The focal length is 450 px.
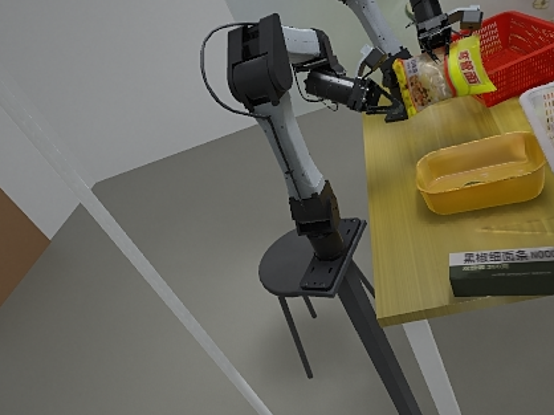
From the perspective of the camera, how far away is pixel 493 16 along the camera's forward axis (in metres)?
1.269

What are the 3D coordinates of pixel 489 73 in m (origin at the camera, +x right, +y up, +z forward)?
(0.487, 0.306, 1.020)

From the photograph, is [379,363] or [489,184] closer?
[489,184]

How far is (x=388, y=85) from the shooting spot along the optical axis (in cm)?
125.1

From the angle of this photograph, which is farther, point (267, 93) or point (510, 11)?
point (510, 11)

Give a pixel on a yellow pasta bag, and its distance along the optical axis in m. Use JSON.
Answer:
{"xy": [457, 78], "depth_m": 0.926}

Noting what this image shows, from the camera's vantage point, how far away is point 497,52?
129.1 cm

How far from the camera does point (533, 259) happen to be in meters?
0.652

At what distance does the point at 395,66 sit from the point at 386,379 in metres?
0.769

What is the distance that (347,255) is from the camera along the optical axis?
894 millimetres

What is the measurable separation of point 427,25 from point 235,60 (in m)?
0.443

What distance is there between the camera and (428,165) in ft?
3.119

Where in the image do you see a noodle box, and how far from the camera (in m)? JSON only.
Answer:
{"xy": [498, 277], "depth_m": 0.652}

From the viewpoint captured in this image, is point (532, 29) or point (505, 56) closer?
point (532, 29)

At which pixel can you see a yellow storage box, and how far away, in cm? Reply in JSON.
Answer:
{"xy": [491, 165], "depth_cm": 92.1}

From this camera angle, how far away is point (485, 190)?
80.4 centimetres

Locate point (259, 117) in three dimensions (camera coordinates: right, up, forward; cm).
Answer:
(-2.9, 15.0, 75.5)

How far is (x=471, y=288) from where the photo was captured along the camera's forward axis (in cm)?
68.3

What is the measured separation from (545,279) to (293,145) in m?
0.443

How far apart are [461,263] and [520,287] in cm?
9.0
